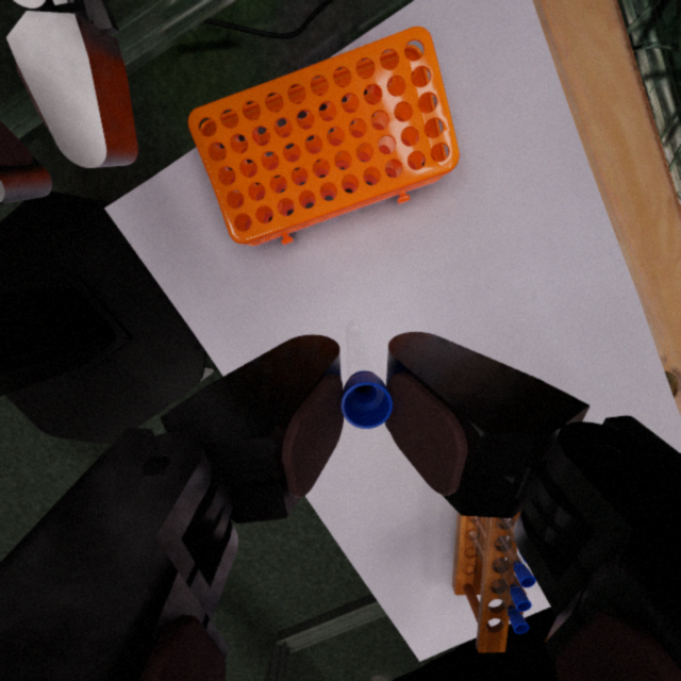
Q: Estimate the camera's range to the spot at pixel <379, 641>.
A: It's about 124.6 centimetres away.
Q: How much farther off is the spot at pixel <63, 52> than the spot at pixel <306, 424>?
A: That's about 4.4 centimetres.
Q: which of the spot at pixel <14, 181> and the orange plastic test tube rack at <386, 142> does the camera see from farther away
A: My answer is the orange plastic test tube rack at <386, 142>.
Q: how much behind the spot at pixel <215, 492> is the spot at pixel <474, 581>
A: 36.9 centimetres behind.
Q: the camera and the spot at pixel <546, 138> more than 20 centimetres apart?
A: yes
